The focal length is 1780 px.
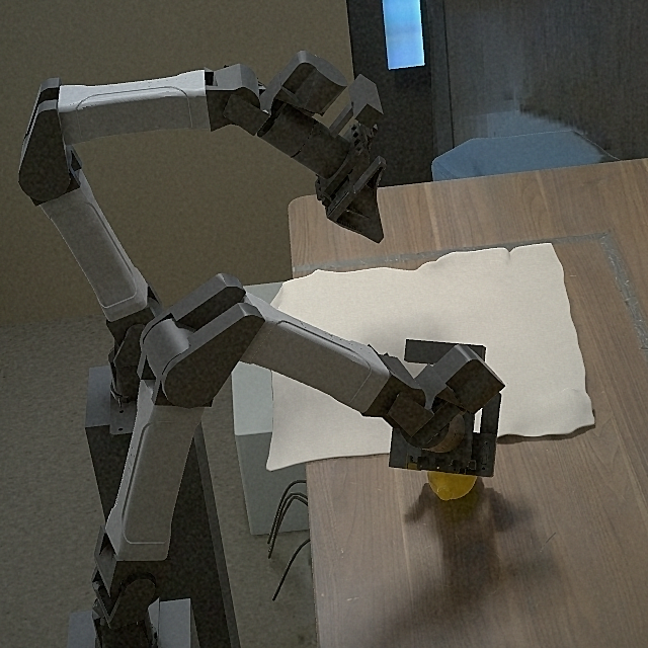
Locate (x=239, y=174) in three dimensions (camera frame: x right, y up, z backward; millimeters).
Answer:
(-192, 339, -4036)

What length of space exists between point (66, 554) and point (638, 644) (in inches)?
70.70

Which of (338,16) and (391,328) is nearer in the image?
(391,328)

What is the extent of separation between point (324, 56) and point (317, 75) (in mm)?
1765

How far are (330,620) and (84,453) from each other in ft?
6.05

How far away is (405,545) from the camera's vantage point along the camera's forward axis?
208.3 cm

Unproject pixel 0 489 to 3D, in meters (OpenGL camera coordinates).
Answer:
(-0.672, -0.344, -3.686)

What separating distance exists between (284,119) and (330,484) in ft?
1.48

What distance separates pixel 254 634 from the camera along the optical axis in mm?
3247

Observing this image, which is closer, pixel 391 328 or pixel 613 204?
pixel 391 328

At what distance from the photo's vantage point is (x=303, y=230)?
106.90 inches

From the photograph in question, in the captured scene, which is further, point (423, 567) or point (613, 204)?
point (613, 204)

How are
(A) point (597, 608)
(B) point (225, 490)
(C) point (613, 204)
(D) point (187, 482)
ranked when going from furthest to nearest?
(B) point (225, 490) → (C) point (613, 204) → (D) point (187, 482) → (A) point (597, 608)

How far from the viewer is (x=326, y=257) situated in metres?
2.64

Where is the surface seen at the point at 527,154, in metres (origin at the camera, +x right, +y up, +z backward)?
(0.446, 0.372, -3.897)

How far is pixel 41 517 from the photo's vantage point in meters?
3.59

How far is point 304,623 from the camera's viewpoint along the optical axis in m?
3.26

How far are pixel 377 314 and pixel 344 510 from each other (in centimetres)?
42.4

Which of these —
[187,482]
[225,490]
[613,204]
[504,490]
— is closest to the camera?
[504,490]

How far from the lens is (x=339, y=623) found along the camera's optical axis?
6.511 feet

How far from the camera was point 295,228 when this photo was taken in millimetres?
2723

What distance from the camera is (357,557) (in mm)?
2074

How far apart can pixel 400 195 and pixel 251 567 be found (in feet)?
3.12
